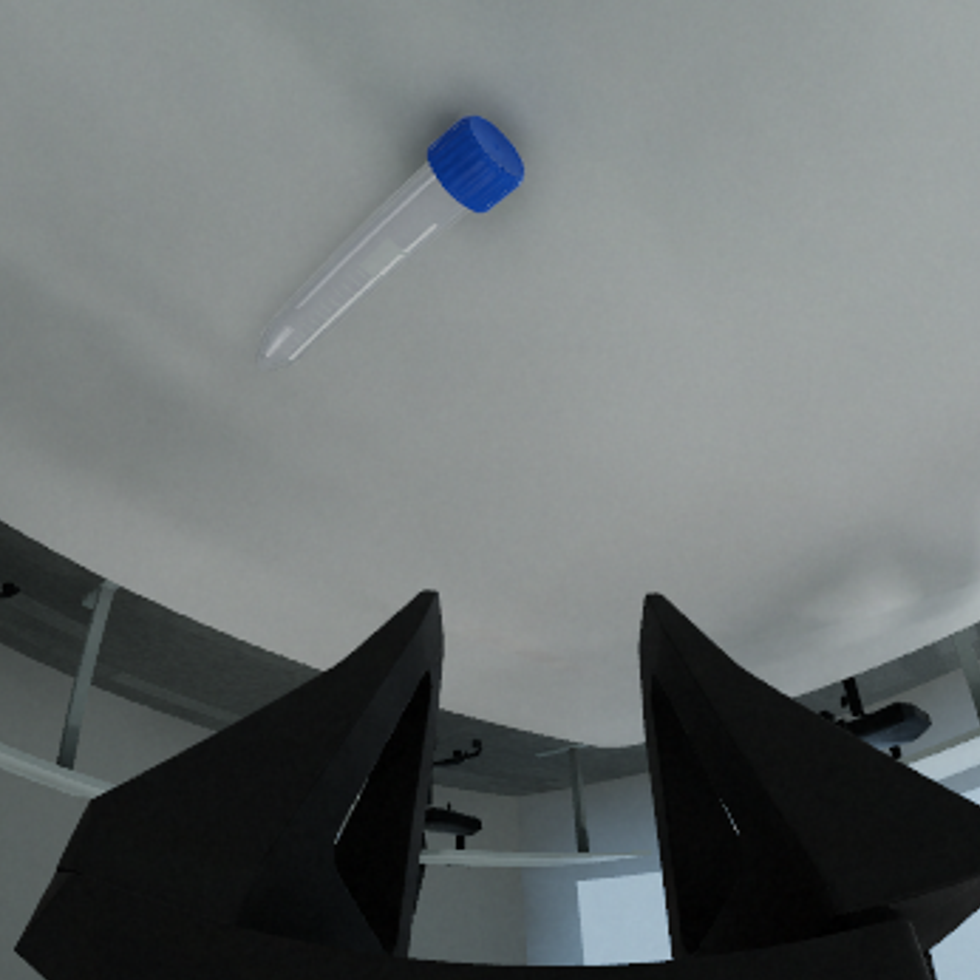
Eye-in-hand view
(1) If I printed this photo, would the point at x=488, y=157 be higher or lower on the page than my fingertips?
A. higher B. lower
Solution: A.
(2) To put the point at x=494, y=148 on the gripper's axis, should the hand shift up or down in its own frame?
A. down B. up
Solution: B.
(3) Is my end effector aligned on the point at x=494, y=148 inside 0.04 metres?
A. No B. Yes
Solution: A.
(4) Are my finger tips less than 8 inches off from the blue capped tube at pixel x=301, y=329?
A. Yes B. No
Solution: A.
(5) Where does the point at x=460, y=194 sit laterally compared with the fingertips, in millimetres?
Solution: 18 millimetres to the left.
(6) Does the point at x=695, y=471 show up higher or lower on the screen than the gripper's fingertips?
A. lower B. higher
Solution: B.
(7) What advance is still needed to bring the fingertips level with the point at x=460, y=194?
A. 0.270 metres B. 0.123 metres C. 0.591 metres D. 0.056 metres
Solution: D.
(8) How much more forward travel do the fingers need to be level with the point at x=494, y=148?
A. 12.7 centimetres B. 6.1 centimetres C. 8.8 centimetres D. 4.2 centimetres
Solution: B.
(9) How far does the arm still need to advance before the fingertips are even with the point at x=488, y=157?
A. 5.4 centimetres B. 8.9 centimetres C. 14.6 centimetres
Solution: A.
